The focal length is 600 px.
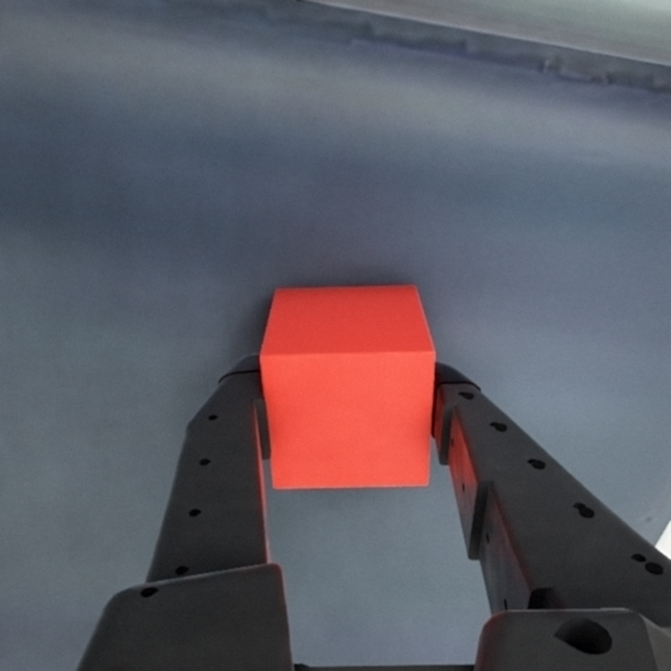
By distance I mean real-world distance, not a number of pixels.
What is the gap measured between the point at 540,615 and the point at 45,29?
11.0 centimetres

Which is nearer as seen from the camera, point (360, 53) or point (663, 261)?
point (360, 53)

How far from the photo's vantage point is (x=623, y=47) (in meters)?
0.082

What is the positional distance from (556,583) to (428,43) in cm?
8.2

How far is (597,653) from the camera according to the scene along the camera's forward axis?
53mm

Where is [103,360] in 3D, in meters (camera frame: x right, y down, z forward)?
(-0.053, 0.006, 0.136)

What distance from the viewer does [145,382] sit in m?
0.138

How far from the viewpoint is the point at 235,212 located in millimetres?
119

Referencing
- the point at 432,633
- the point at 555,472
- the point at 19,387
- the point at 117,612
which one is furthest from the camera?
the point at 432,633

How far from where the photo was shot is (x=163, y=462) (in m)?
0.149

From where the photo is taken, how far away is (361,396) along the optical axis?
105mm

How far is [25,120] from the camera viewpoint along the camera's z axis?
0.110 metres

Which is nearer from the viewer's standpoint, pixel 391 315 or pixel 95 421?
pixel 391 315

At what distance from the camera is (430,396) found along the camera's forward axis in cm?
10.5

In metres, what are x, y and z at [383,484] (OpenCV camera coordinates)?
(0.009, 0.029, 0.114)

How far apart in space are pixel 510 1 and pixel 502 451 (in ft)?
0.204

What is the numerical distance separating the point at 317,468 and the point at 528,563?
5.0cm

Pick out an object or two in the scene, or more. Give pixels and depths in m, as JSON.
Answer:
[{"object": "red cube", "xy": [325, 396], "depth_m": 0.105}]
